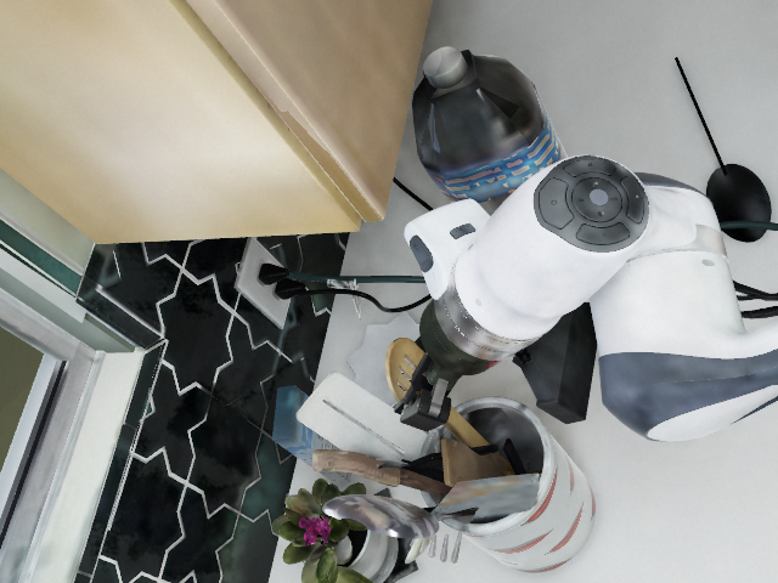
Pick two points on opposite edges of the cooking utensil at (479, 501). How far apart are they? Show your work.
Real size ≈ 9.2 cm
Edges: (435, 507), (537, 494)
Size in the image = √((537 - 435)² + (507 - 494)²) = 103 px
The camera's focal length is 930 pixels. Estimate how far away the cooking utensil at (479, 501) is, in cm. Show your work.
Distance from the camera = focal length · real size / size in the image = 930 · 9.2 / 103 = 83.1 cm
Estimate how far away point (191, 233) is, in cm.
86.7
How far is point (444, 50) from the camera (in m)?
1.032
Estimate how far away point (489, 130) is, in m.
1.036
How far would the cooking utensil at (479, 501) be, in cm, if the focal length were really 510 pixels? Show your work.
Distance from the camera = focal length · real size / size in the image = 510 · 9.2 / 103 = 45.6 cm
